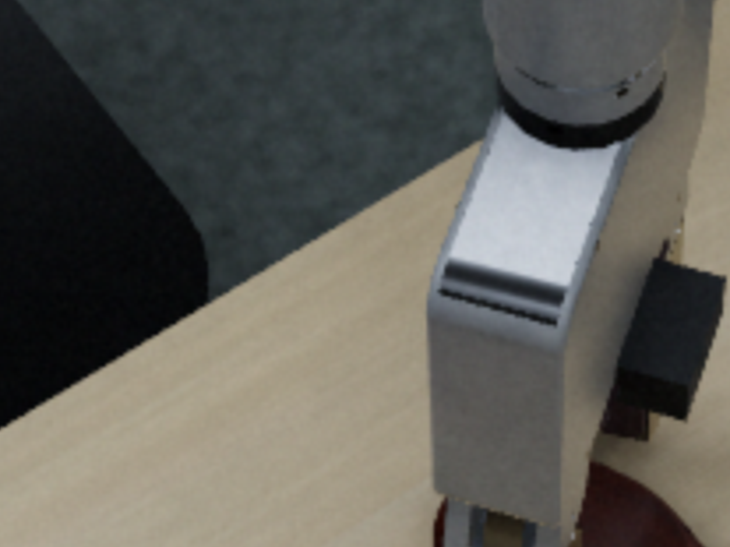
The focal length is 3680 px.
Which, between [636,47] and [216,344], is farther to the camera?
[216,344]

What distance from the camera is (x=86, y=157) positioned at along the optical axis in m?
1.80

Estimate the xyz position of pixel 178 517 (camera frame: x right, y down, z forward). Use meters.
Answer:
(-0.066, 0.085, 1.296)

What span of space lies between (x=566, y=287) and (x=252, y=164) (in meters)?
1.13

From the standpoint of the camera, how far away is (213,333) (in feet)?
4.37

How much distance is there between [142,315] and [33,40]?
0.554 feet

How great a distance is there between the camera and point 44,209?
1787 millimetres

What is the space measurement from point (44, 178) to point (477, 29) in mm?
421

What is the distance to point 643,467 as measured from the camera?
51.14 inches

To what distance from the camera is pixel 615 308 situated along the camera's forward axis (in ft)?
3.50

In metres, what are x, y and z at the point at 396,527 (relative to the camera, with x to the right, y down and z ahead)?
(0.011, 0.089, 1.291)

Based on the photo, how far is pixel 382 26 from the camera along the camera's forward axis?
214.5 centimetres

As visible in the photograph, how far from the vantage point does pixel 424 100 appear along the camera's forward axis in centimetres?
211.8

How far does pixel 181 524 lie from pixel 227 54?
87.1 centimetres

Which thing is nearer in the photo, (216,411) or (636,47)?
(636,47)

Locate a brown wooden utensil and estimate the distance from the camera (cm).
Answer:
(618,517), 128.0 cm

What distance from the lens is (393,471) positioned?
1302 millimetres
